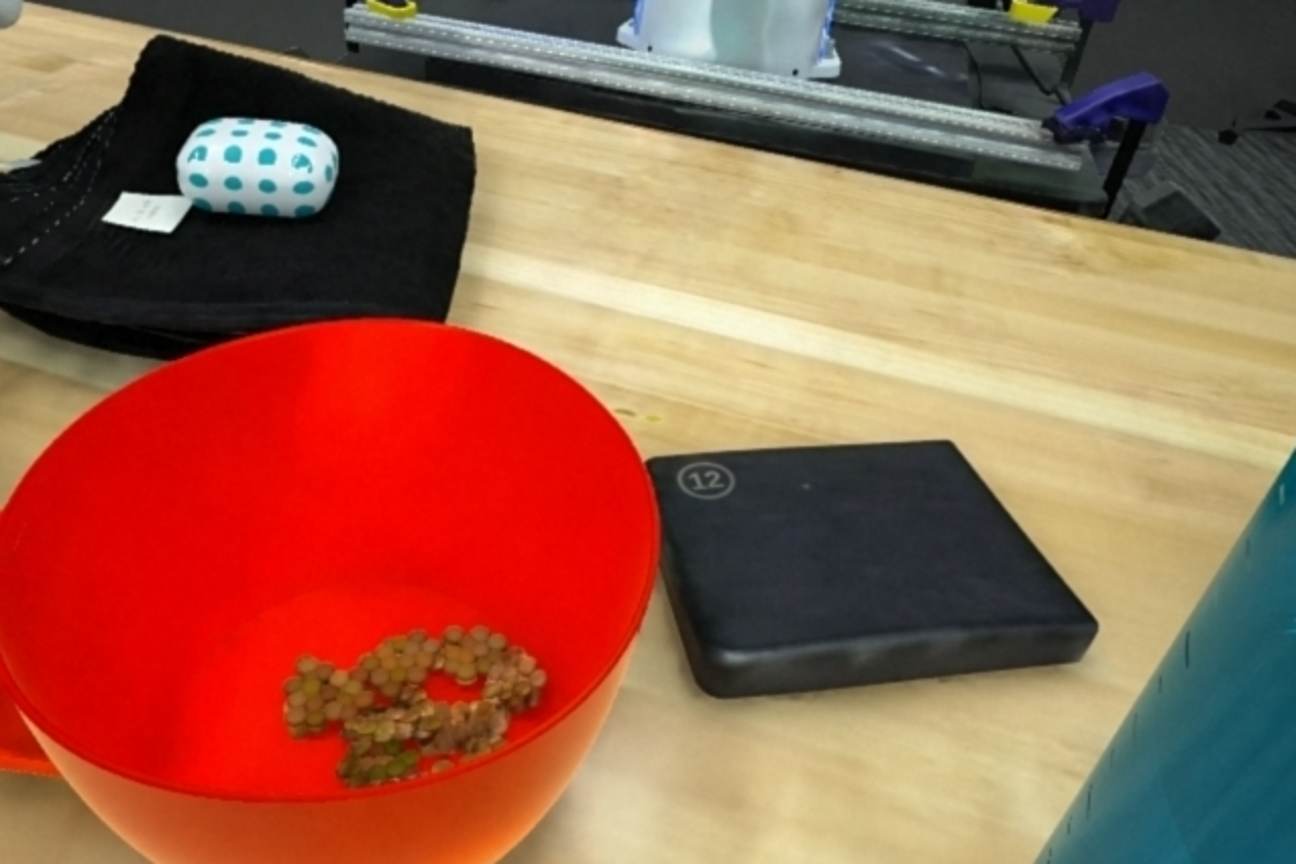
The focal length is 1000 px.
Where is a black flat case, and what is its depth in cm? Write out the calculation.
Position in the image: (928, 557)
Edge pixels: (662, 580), (1037, 546)
Size in pixels = √((1037 − 662)² + (580 − 546)²) = 377 px
True size ≈ 12.1 cm
Distance from the camera = focal length × true size / size in pixels = 1000 × 12.1 / 377 = 32.1 cm
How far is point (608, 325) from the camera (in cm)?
43.0
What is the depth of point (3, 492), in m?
0.321
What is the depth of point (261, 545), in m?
0.285
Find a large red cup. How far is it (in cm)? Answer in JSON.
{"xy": [314, 451], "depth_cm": 28.5}
